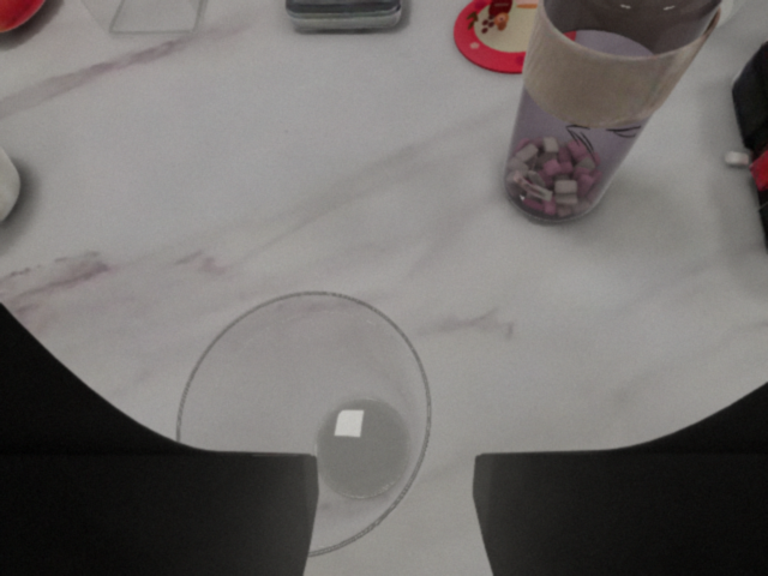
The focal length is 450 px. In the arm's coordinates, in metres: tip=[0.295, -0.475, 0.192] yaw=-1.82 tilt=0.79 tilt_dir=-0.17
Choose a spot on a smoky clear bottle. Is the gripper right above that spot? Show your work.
Smoky clear bottle: pixel (607, 91)
Where the gripper would land: (411, 478)
Error right in the picture ≈ 0.105 m
Error up in the picture ≈ 0.176 m
Picture right, in the arm's axes = (cos(yaw), sin(yaw)) = (cos(-1.82), sin(-1.82)) = (-0.247, -0.969)
Picture up, in the arm's axes = (-sin(yaw), cos(yaw)) = (0.969, -0.247)
Move = error right × picture right + error up × picture up = 0.105 × (-0.247, -0.969) + 0.176 × (0.969, -0.247) = (0.145, -0.145) m
New position = tip + move = (0.295, -0.475) + (0.145, -0.145) = (0.440, -0.620) m
Distance to move = √(0.145² + (-0.145)²) = 0.205 m
Lined up (within 0.02 m)? 0.205 ≥ 0.02, so no
